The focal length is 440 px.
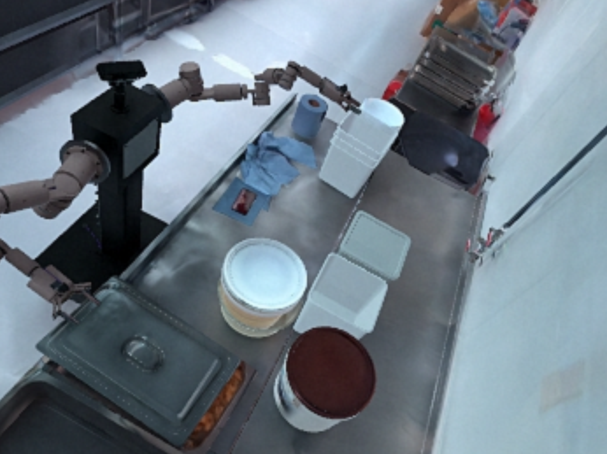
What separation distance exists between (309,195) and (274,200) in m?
0.19

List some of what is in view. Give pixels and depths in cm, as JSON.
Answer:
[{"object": "white square tub", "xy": [358, 291], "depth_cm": 165.8}, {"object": "steel pan cover", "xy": [162, 356], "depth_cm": 132.9}]

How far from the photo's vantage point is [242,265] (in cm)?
146.2

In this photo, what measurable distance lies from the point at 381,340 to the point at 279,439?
22.08 inches

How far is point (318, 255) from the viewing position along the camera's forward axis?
187.4 cm

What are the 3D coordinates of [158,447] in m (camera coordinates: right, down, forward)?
(-0.379, 0.580, 1.125)

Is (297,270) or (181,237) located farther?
(181,237)

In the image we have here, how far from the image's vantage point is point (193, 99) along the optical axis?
1978 mm

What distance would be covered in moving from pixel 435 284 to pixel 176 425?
1.26m

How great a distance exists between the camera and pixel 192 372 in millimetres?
1320

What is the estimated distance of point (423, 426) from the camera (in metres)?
1.52

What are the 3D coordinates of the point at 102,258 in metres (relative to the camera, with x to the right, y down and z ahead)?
(-1.003, 0.160, 2.203)

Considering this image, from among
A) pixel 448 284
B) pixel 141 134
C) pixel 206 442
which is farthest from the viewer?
pixel 448 284

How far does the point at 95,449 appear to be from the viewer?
1163 millimetres

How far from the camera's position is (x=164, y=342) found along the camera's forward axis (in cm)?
135.3

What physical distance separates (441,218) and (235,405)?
146.3cm

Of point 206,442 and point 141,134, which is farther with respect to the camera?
point 141,134

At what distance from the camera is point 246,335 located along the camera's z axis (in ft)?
5.04
